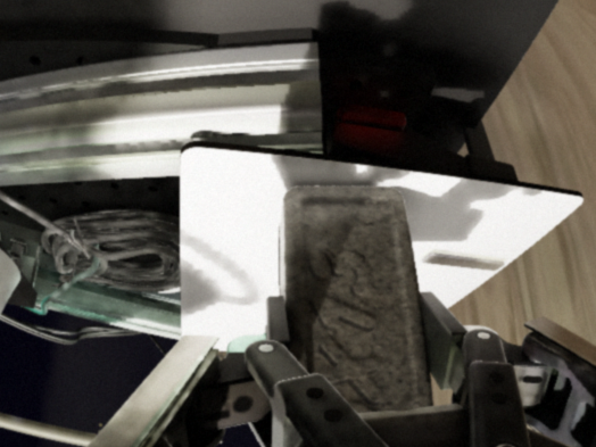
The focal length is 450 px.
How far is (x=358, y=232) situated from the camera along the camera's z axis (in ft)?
0.578

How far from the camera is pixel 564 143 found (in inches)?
19.15

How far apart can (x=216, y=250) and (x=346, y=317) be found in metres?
0.098

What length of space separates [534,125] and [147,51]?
1.765 feet

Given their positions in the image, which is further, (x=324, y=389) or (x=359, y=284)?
(x=359, y=284)

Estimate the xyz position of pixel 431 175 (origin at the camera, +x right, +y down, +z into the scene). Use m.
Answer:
(0.056, -0.020, 0.182)

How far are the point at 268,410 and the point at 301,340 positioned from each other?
35 millimetres

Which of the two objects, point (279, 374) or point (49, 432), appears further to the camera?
point (49, 432)

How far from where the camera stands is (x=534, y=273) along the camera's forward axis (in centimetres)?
51.7

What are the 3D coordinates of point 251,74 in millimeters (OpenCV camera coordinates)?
(-19, -62, 179)

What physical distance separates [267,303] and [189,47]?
11.2 cm

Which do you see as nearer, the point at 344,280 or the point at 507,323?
the point at 344,280

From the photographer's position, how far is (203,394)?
110 mm

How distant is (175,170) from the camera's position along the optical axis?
0.188 meters

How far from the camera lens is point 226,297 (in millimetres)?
293

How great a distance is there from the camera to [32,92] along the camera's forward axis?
0.576 ft

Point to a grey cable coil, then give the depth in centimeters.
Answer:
(131,274), 35.5 centimeters

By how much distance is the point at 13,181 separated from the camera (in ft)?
0.633
